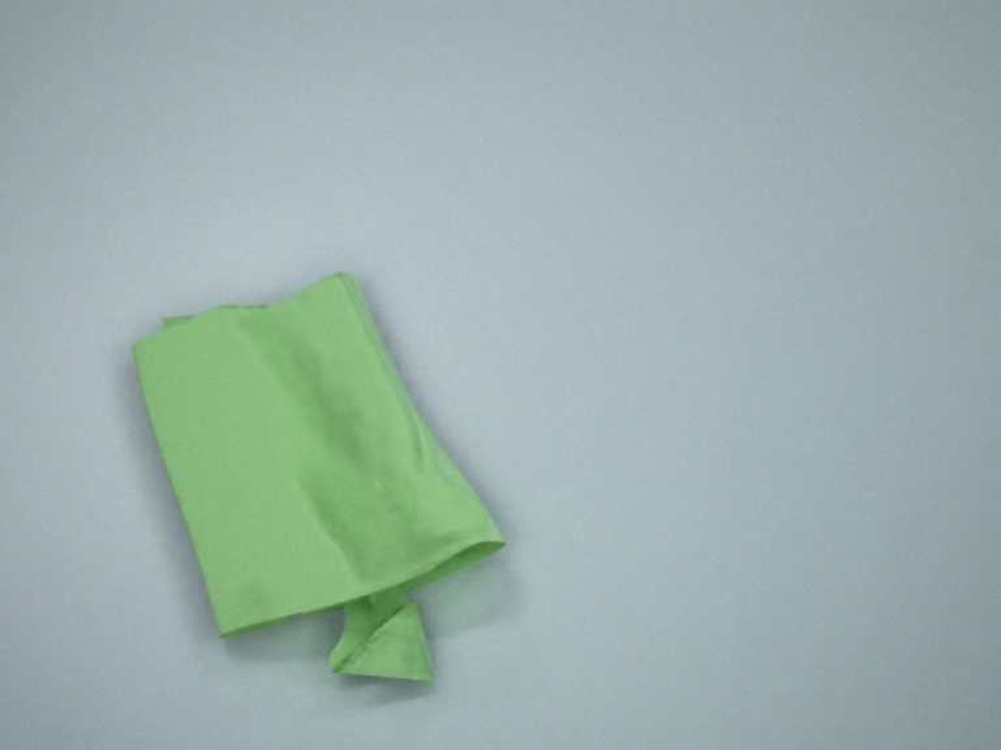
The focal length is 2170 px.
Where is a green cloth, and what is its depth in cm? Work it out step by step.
Pixel: (288, 469)
Edges: (189, 534), (445, 451)
Size in pixels = sqrt((445 - 189)^2 + (534 - 451)^2) = 269 px
Actual size: about 7.3 cm
Distance = focal length * actual size / size in pixels = 2170 * 7.3 / 269 = 58.9 cm
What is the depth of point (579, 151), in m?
0.66
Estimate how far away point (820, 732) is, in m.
0.57
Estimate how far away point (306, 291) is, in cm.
61.2
